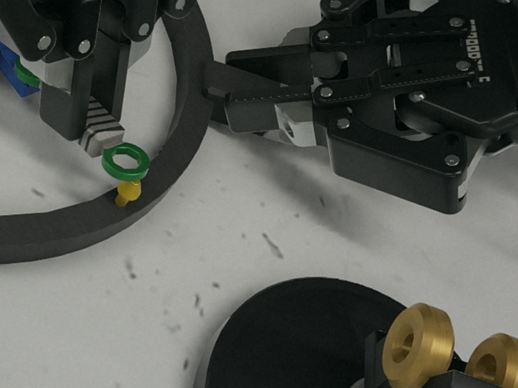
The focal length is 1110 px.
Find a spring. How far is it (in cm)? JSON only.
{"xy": [97, 134], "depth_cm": 41.6}
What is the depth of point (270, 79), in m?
0.50
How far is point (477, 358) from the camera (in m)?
0.38
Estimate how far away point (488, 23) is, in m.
0.48
